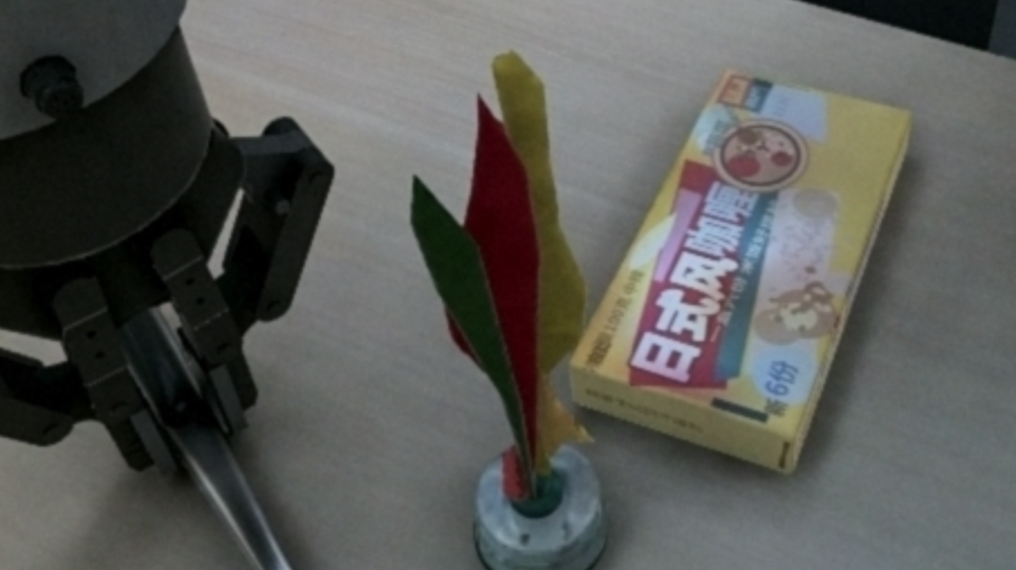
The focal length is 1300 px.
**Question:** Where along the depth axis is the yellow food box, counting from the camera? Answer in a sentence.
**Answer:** I'd estimate 43.4cm.

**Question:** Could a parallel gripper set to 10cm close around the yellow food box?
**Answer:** Yes.

